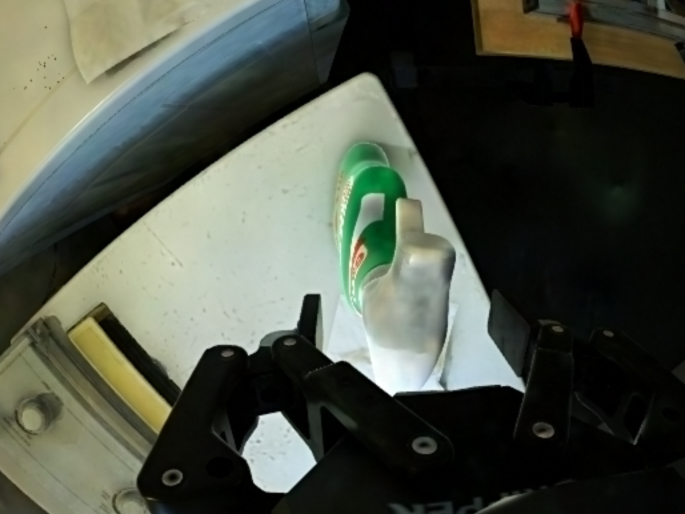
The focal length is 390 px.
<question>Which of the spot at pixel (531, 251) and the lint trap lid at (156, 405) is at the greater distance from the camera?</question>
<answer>the spot at pixel (531, 251)</answer>
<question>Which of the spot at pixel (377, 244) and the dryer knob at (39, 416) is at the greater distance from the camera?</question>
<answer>the dryer knob at (39, 416)</answer>
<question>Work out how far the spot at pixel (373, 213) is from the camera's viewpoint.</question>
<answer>25.0 centimetres</answer>
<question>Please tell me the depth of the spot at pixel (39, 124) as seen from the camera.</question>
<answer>26.6 centimetres</answer>
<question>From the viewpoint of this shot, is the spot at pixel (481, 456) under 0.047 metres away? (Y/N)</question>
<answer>N</answer>
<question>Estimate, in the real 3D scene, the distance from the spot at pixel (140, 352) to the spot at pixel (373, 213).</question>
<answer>37.3 centimetres</answer>
